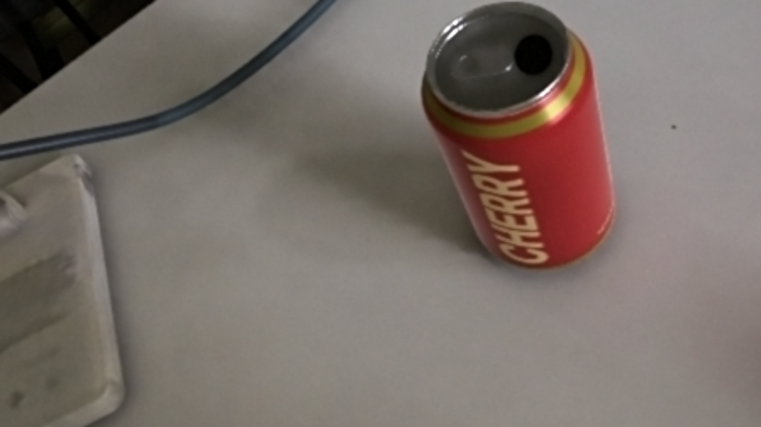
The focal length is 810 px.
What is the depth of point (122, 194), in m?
0.51
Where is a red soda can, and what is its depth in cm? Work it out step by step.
Pixel: (517, 99)
Edges: (442, 152), (601, 120)
Apparent size = sqrt((601 - 442)^2 + (152 - 120)^2) = 162 px
Physical size ≈ 6.1 cm
Distance from the camera = focal length * physical size / apparent size = 810 * 6.1 / 162 = 30.5 cm
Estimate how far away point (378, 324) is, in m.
0.39
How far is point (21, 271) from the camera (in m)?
0.47
